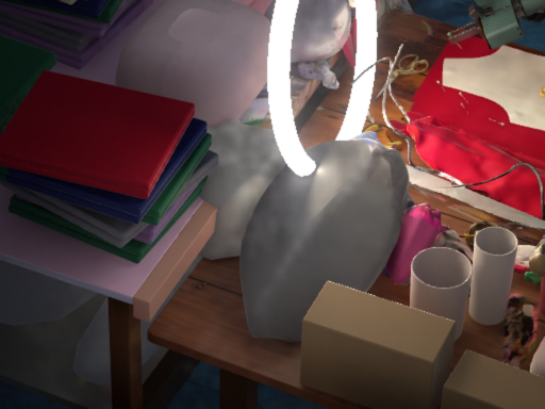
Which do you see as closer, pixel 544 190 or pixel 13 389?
pixel 544 190

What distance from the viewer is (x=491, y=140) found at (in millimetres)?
4682

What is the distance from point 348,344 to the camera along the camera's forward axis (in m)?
4.00

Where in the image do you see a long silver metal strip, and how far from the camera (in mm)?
(427,180), 4521 mm

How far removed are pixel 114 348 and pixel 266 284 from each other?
0.33 meters

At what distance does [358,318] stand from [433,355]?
16.2cm

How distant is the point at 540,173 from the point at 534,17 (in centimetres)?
56.7

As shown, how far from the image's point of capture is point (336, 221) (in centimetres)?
422.5

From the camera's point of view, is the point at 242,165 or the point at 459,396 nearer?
the point at 459,396

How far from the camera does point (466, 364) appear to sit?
4.00 metres

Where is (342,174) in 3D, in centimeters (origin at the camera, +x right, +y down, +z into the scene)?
(13.7, -6.0, 428.3)

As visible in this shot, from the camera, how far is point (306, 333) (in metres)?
4.03

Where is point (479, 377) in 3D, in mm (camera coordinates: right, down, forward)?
(377, 315, 3971)

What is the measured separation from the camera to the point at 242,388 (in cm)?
432.0

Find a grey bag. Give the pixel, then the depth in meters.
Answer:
(287,224), 4.221 meters

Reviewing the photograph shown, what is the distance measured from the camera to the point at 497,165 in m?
4.56

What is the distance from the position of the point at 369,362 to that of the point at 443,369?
0.14 meters

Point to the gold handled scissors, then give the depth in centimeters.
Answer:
(409, 68), 485.8 centimeters

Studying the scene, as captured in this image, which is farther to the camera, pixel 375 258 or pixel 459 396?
pixel 375 258

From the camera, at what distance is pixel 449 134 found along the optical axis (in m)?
4.62
